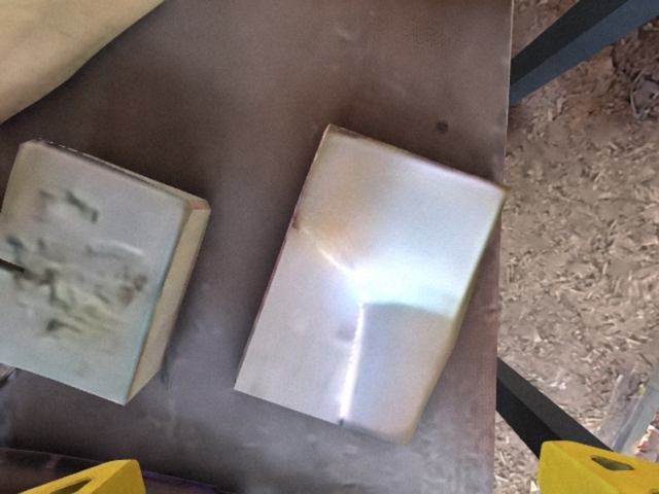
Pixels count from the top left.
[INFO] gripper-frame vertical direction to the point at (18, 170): up
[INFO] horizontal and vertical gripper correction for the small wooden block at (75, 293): left: 0.097 m / up: 0.018 m
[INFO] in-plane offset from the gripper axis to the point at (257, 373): left: 0.033 m / down: 0.025 m
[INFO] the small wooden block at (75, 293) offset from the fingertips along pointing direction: 0.061 m
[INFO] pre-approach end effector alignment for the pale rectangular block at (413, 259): right: 0.035 m / up: 0.024 m
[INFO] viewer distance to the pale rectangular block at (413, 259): 0.157 m
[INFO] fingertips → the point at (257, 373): 0.081 m
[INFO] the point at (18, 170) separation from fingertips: 0.150 m
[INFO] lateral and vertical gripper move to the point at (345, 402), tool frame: right: 0.006 m / down: 0.039 m
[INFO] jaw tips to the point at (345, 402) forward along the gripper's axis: 0.068 m
